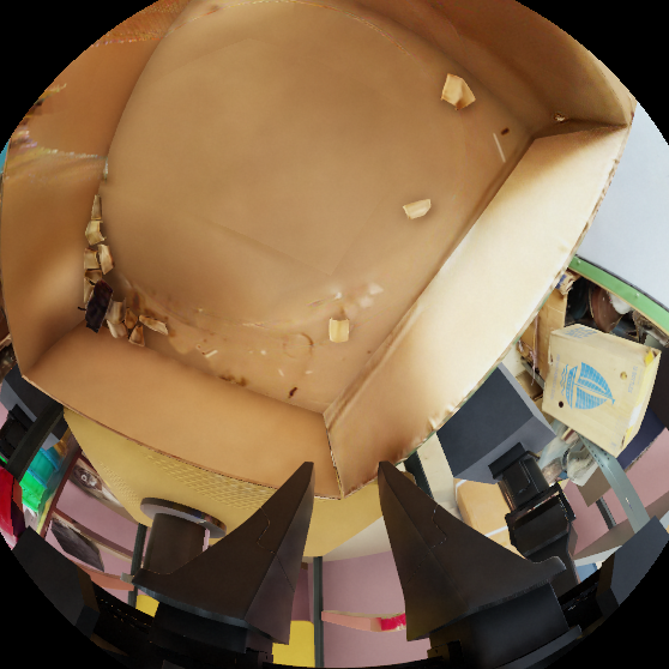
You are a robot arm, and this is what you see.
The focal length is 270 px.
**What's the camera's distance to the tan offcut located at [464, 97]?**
87 mm

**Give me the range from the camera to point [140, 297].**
138 mm

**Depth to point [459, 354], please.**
111 mm

